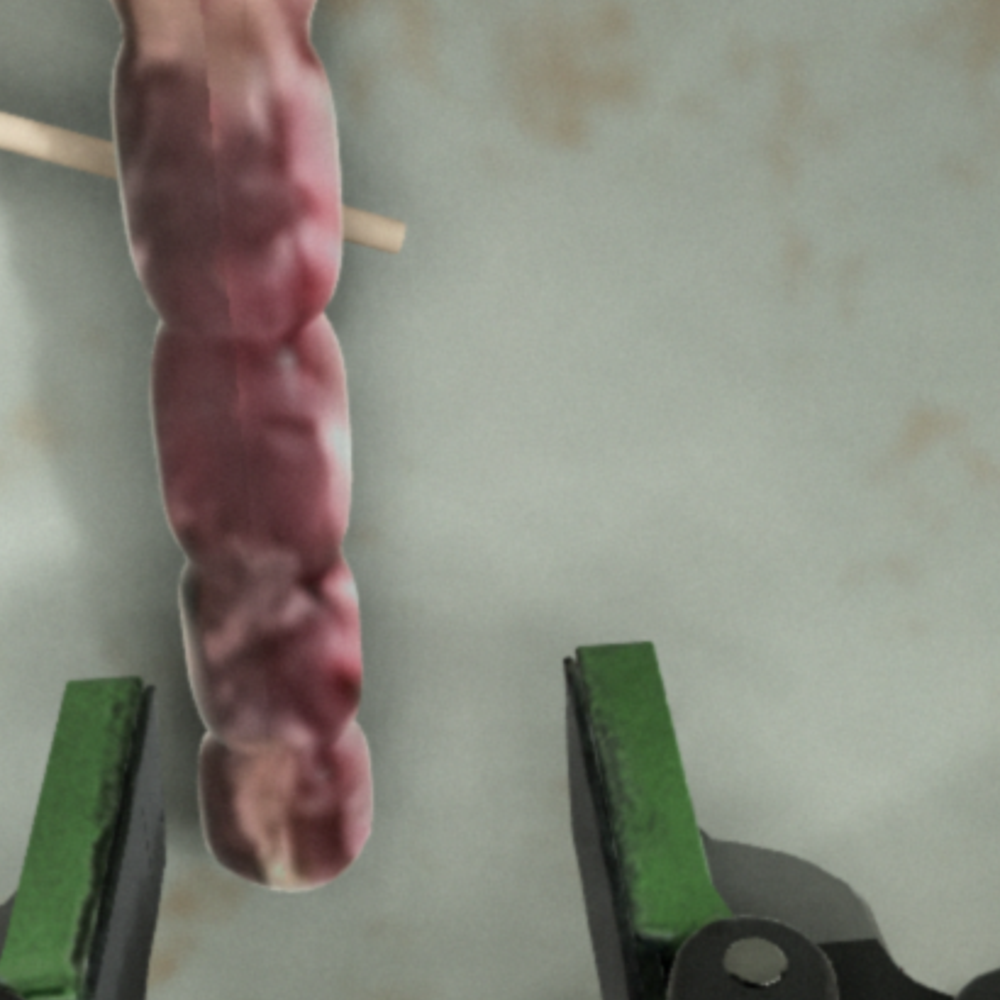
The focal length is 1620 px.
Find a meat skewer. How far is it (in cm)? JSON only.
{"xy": [230, 140], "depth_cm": 16.8}
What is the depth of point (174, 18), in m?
0.162
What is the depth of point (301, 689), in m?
0.206
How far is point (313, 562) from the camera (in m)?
0.198
